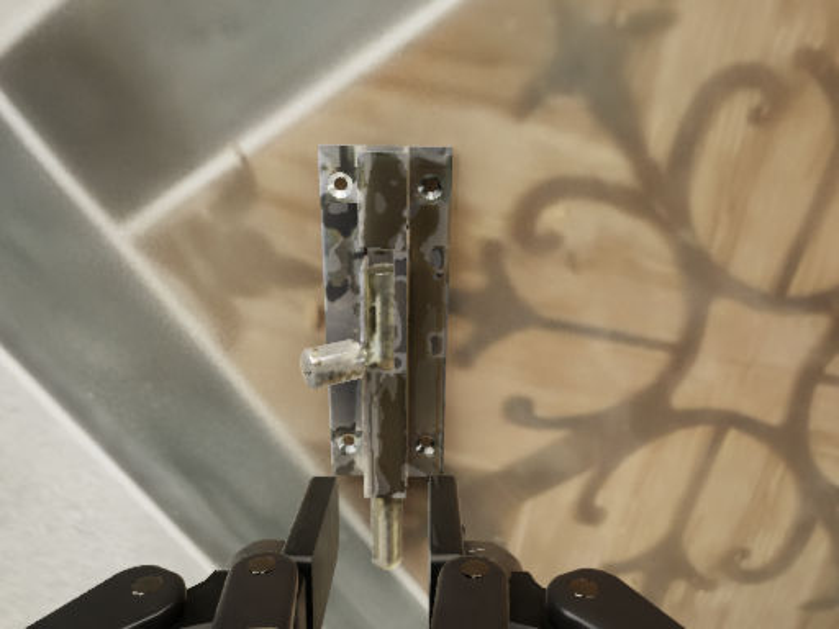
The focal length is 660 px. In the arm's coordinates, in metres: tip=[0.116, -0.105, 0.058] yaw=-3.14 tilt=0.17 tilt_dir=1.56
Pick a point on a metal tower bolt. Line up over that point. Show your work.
Metal tower bolt: at (371, 215)
Going straight down, the gripper lands at: (388, 466)
Error right in the image ≈ -0.003 m
Error up in the image ≈ 0.071 m
Image right, in the arm's axes = (cos(yaw), sin(yaw)) = (cos(-3.14), sin(-3.14)) = (-1.000, -0.002)
Image up, in the arm's axes = (-sin(yaw), cos(yaw)) = (0.002, -1.000)
Move = error right × image right + error up × image up = -0.003 × (-1.000, -0.002) + 0.071 × (0.002, -1.000) = (0.003, -0.071) m
New position = tip + move = (0.116, -0.105) + (0.003, -0.071) = (0.119, -0.176) m
Length of the move = √(0.003² + (-0.071)²) = 0.071 m
Lined up to begin with (within 0.02 m)? 0.071 ≥ 0.02, so no
